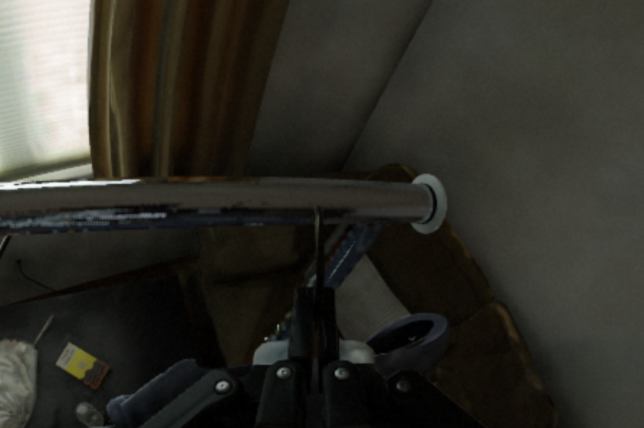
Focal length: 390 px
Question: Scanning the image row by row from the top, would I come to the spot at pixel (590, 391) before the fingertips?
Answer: No

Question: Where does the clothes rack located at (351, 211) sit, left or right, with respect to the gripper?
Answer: Right

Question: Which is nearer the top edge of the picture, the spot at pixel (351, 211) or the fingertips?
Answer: The spot at pixel (351, 211)

